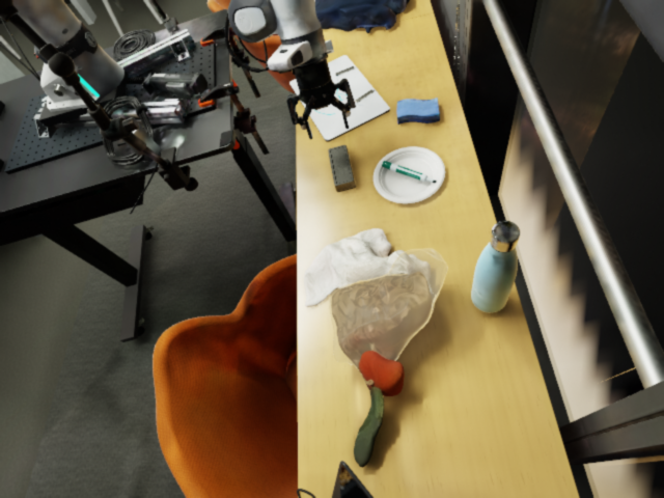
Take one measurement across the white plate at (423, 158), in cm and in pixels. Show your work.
Real size ≈ 17.2 cm
Edges: (373, 174), (445, 174)
Apparent size = 445 - 373 = 72 px
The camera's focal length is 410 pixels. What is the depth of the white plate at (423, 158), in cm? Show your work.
Depth = focal length × real size / apparent size = 410 × 17.2 / 72 = 97.9 cm
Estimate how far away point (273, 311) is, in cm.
109.8
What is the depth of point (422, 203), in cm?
96.1
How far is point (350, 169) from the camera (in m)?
1.027
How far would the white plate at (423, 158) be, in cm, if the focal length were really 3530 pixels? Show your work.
Depth = focal length × real size / apparent size = 3530 × 17.2 / 72 = 843.3 cm
